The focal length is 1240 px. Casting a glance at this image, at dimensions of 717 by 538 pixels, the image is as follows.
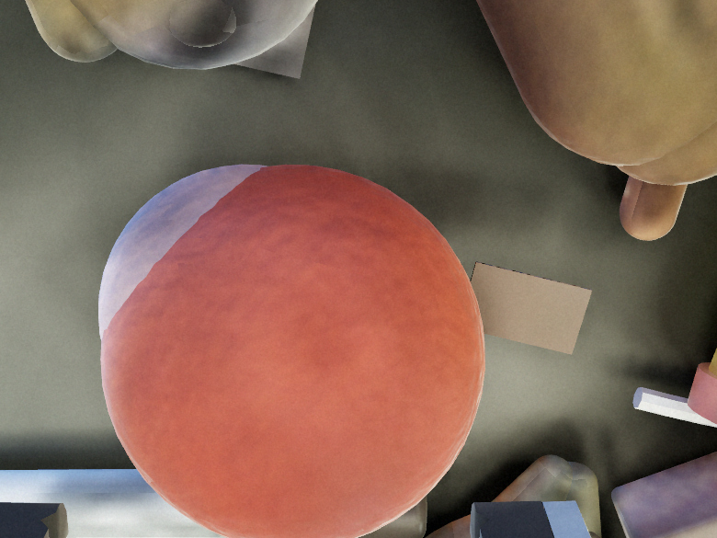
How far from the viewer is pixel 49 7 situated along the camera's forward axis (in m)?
0.198

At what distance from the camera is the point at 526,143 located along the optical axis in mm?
267

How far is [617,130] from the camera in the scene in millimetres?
226

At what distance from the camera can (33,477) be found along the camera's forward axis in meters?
0.276

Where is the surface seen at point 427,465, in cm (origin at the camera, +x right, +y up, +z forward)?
(1.2, -3.5, 22.1)

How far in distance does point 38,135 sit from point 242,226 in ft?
0.239

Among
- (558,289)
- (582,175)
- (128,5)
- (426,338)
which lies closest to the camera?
(128,5)

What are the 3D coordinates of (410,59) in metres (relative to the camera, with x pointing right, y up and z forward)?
(0.011, 0.044, 0.261)

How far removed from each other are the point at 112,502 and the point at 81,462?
1.8 cm

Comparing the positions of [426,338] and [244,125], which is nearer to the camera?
[426,338]

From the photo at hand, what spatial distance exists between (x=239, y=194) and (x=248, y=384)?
3.7cm

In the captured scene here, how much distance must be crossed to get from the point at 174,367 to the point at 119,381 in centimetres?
1.6

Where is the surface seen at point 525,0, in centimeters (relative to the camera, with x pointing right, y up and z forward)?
(2.9, 4.7, 21.9)

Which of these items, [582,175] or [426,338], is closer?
[426,338]

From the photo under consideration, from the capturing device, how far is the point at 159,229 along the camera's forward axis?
222 millimetres

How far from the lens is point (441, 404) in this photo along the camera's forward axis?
0.711ft

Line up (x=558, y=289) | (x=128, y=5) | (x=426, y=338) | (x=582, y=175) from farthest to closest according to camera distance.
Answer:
(x=582, y=175) → (x=558, y=289) → (x=426, y=338) → (x=128, y=5)

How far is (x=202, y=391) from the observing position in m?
0.207

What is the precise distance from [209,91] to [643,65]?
93 mm

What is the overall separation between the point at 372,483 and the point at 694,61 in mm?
92

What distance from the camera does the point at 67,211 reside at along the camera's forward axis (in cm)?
26.9

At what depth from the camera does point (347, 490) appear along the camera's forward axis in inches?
8.37

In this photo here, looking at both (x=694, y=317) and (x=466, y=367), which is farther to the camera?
(x=694, y=317)
